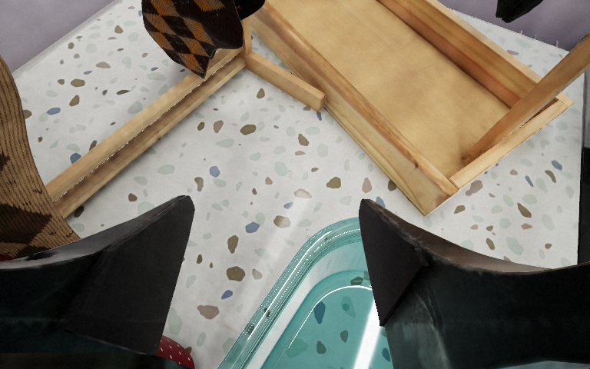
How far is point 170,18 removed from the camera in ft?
0.867

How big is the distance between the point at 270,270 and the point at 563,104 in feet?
1.311

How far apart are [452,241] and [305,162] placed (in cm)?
18.6

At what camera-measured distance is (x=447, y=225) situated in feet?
1.104

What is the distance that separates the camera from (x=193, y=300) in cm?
28.1

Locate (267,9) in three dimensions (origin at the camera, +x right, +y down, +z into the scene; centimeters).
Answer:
(-3.7, -23.5, 40.2)

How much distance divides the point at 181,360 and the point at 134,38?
42.8 centimetres

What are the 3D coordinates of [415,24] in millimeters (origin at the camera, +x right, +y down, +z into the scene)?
(190, -254, 474)

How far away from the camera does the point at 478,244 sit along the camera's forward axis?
0.329 m

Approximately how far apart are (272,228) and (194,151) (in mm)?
133

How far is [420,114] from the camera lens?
0.402 metres

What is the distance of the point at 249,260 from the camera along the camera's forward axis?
30.2 centimetres

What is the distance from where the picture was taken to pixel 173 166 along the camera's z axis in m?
0.344

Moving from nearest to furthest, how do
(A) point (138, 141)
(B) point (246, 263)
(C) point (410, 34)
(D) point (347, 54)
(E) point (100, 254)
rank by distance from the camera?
(E) point (100, 254), (B) point (246, 263), (A) point (138, 141), (D) point (347, 54), (C) point (410, 34)

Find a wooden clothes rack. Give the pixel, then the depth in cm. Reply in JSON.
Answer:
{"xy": [264, 66], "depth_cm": 39.5}

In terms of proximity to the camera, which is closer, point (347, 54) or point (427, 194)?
point (427, 194)

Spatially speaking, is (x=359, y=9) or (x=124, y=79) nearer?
(x=124, y=79)

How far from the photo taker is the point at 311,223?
0.326 metres
